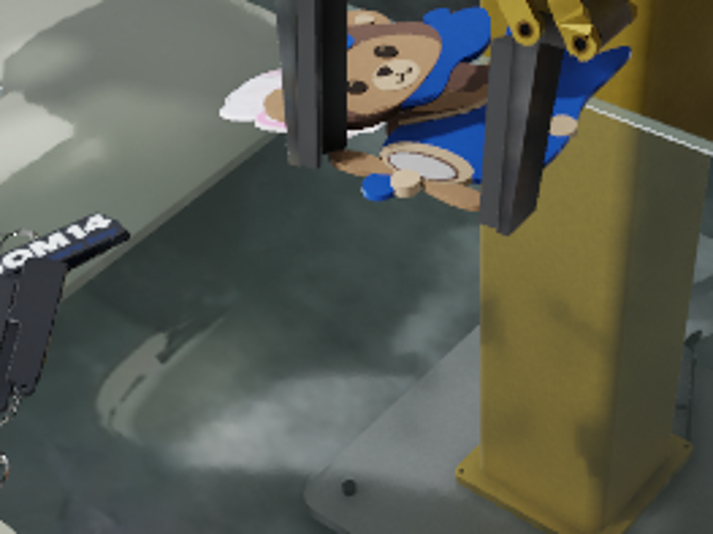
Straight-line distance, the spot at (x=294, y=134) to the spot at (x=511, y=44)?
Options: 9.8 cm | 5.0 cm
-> 9.8 cm
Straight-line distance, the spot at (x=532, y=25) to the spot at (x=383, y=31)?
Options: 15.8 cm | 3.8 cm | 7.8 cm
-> 15.8 cm
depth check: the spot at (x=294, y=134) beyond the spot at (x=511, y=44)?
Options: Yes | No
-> Yes
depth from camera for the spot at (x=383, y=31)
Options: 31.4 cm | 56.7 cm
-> 56.7 cm
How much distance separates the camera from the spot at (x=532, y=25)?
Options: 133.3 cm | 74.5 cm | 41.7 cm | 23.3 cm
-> 41.7 cm
